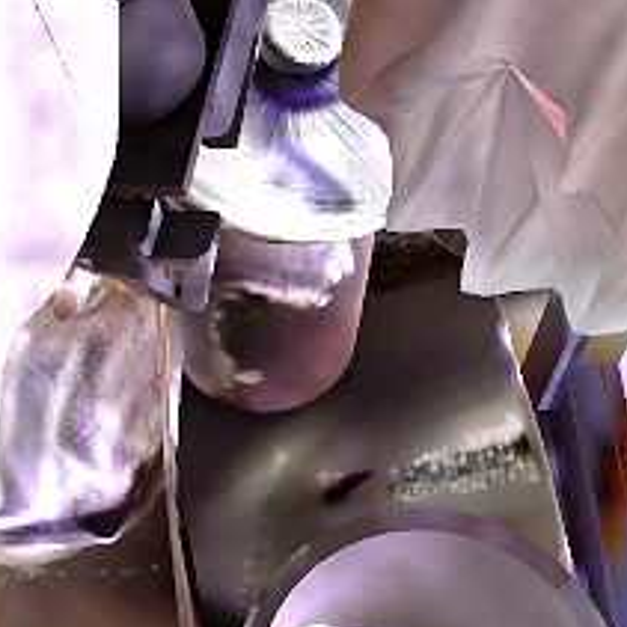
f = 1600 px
the surface at (167,554) to the pot at pixel (402,560) depth separation (inches)	5
distance from camera to the surface at (334,251) (inches)	35
depth order the surface at (265,129) vs the surface at (417,310) - farther	surface at (417,310)
the surface at (129,132) distance from lens (inches)	22
farther from viewpoint the surface at (179,105) vs the surface at (49,22)	surface at (179,105)
spatial distance the pot at pixel (402,560) to the surface at (417,310) (inches)	11
straight-line distance the surface at (129,132) to the surface at (49,22) (inches)	6
